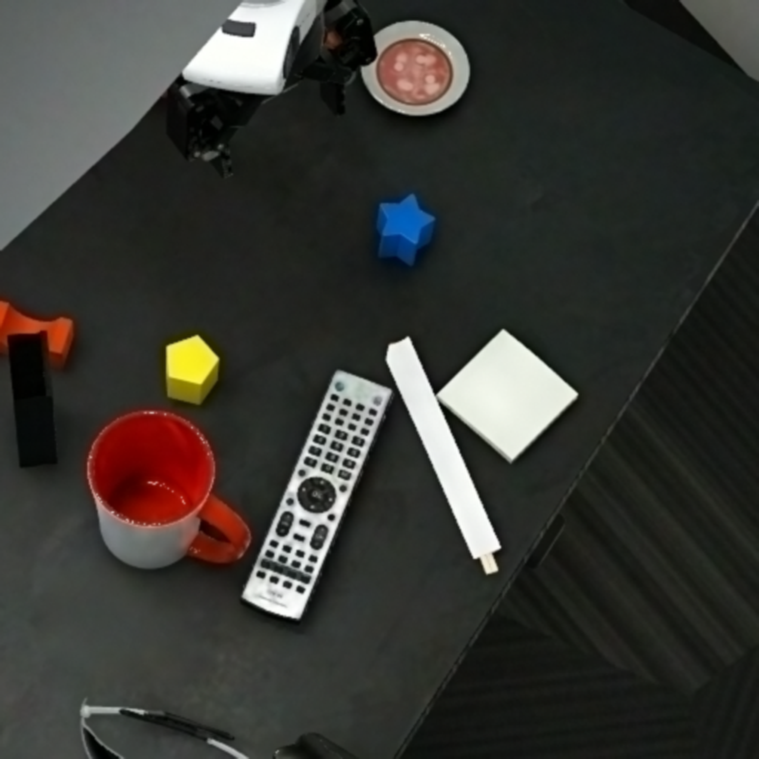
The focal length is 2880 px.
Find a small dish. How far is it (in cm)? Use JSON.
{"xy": [430, 64], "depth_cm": 234.0}
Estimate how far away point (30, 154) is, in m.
0.244
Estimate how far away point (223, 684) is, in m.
2.117
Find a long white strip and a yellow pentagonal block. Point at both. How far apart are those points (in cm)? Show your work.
Long white strip: pixel (436, 446), depth ~ 220.3 cm
Yellow pentagonal block: pixel (184, 359), depth ~ 217.7 cm
Offset in the image plane ~ 20.2 cm
Depth offset = 220.3 - 217.7 = 2.6 cm
Straight-line distance = sqrt(offset in the image plane**2 + depth offset**2) = sqrt(20.2**2 + 2.6**2) = 20.4 cm
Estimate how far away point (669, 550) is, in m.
3.087
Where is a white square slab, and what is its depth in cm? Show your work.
Position in the image: (522, 386)
Edges: (471, 360), (542, 431)
Apparent size = sqrt((542 - 471)**2 + (431 - 360)**2) = 100 px
True size ~ 7.9 cm
Distance from the camera = focal length * true size / apparent size = 2880 * 7.9 / 100 = 227.5 cm
